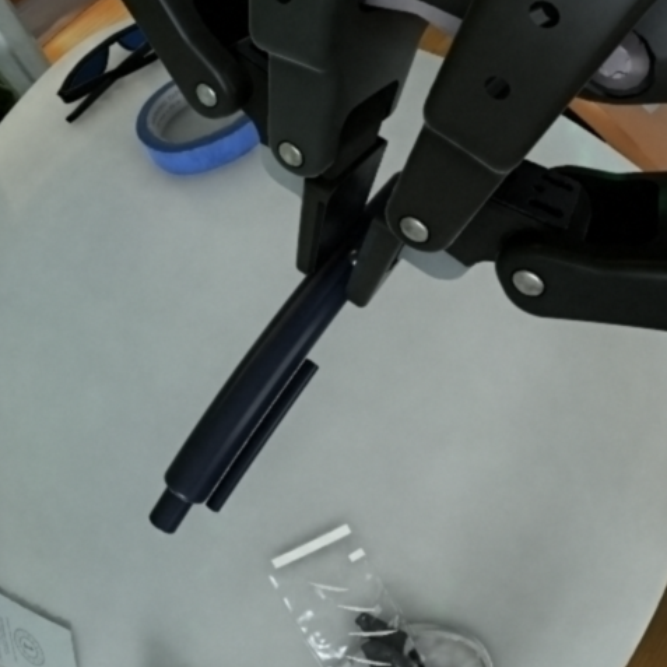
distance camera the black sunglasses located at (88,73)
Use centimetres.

roughly 25 cm

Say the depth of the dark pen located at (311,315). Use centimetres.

roughly 9 cm

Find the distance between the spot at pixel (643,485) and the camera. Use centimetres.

roughly 18 cm

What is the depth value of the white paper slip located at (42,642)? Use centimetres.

roughly 14 cm

